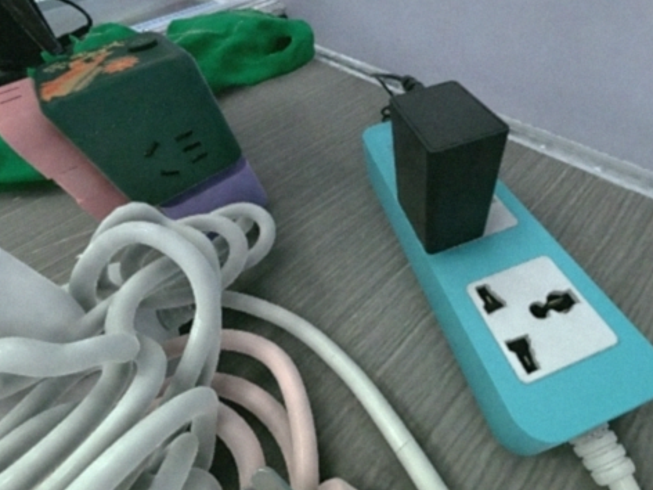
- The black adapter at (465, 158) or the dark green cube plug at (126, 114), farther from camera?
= dark green cube plug
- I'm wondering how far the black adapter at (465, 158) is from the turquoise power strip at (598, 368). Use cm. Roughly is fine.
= 7
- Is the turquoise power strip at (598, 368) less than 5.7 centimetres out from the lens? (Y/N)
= N
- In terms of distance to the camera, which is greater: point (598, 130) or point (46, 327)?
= point (598, 130)
